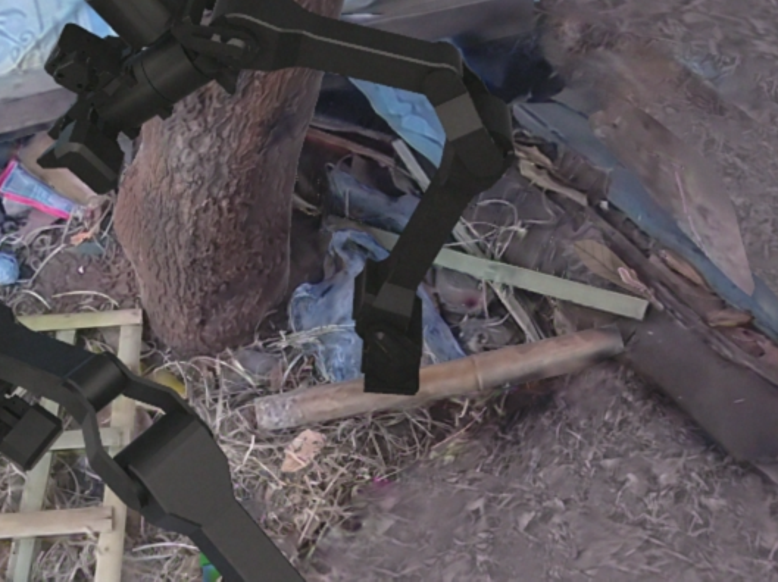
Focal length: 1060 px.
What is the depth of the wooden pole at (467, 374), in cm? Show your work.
Actual size ≈ 46.2 cm
Edge pixels: (255, 418), (623, 342)
Size in pixels = √((623 - 255)² + (418 - 342)²) = 376 px
Distance = focal length × actual size / size in pixels = 1060 × 46.2 / 376 = 130.2 cm
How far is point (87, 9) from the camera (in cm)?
149.7
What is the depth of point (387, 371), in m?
1.222
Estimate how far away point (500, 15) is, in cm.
169.6
